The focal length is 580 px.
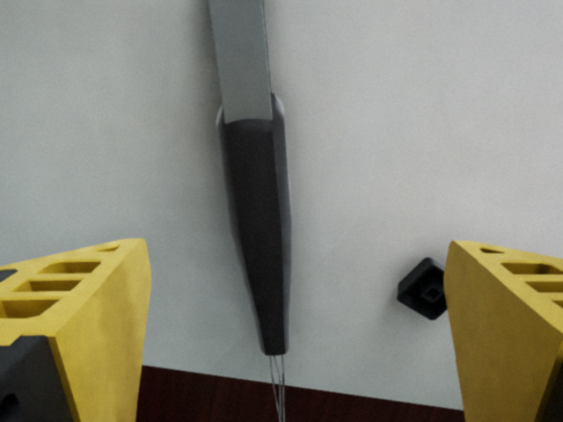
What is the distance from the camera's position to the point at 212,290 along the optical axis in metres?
0.20

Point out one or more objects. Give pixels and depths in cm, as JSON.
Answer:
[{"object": "dark handled utensil", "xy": [268, 253], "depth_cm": 16.3}, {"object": "removed black keycap", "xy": [427, 286], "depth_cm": 19.3}]

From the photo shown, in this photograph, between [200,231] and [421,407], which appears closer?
[200,231]

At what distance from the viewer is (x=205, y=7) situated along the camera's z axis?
5.95 inches

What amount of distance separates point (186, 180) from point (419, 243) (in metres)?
0.08

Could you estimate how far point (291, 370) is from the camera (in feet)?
0.73

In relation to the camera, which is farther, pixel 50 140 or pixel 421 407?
pixel 421 407

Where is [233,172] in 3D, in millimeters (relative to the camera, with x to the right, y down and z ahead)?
(-12, -10, 149)

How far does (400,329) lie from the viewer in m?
0.21

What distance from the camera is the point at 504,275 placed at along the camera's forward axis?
112 millimetres

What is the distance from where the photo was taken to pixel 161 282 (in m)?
0.20

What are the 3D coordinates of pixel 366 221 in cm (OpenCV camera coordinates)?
(2.7, 0.4, 18.7)

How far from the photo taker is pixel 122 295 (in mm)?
122

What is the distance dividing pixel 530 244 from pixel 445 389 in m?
0.07

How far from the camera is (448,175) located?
0.586 ft

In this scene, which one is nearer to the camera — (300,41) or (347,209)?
(300,41)

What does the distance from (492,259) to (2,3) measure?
13.6 cm
